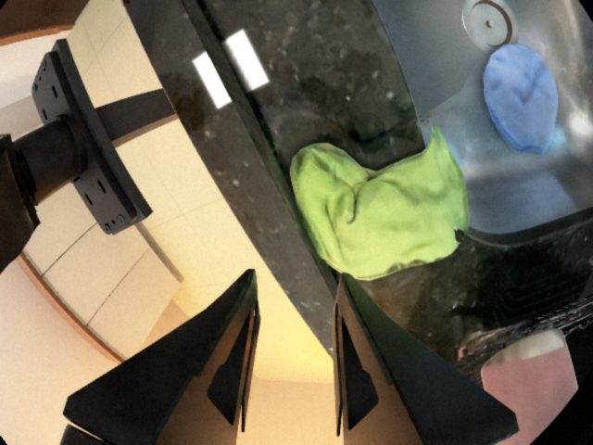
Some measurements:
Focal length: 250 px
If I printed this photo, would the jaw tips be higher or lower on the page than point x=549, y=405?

higher

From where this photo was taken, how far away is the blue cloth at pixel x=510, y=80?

18.0 cm

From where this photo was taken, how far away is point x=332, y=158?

16.4 cm

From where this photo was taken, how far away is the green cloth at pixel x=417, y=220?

17.3 cm

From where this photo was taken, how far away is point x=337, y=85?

13.9 cm

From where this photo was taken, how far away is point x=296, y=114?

15.6 cm

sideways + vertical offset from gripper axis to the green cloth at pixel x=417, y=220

8.9 cm right and 1.6 cm down

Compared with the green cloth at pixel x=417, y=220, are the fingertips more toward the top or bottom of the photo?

bottom

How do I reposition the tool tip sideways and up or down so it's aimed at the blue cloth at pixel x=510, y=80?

24.2 cm right and 11.8 cm up

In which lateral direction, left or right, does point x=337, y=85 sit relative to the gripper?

right

